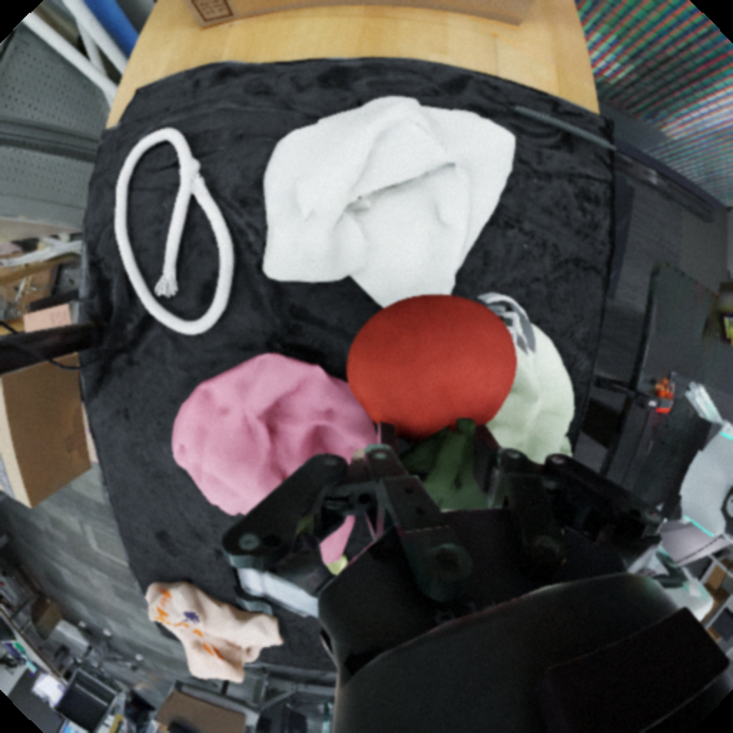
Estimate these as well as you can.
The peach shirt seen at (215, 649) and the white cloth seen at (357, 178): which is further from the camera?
the peach shirt

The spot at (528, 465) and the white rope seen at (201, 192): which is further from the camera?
the white rope seen at (201, 192)

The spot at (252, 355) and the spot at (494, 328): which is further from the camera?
the spot at (252, 355)

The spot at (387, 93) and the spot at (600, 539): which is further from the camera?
the spot at (387, 93)

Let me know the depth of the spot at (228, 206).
274 millimeters

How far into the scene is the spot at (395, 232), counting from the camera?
277 millimeters

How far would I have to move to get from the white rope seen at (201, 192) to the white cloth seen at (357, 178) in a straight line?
158 millimeters

